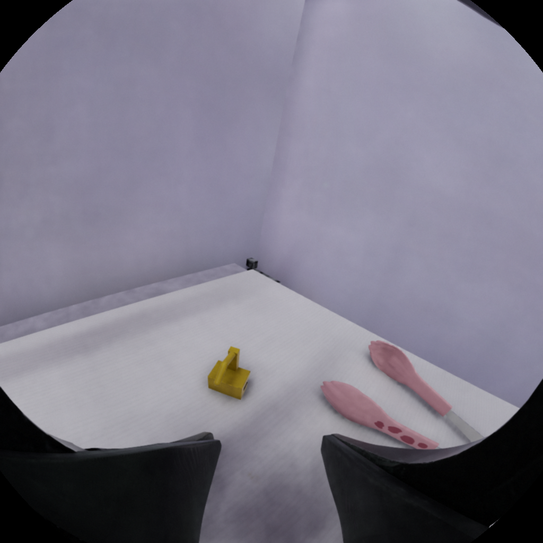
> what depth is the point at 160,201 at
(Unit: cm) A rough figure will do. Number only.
28
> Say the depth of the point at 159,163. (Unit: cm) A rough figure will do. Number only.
25
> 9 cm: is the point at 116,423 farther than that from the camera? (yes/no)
yes
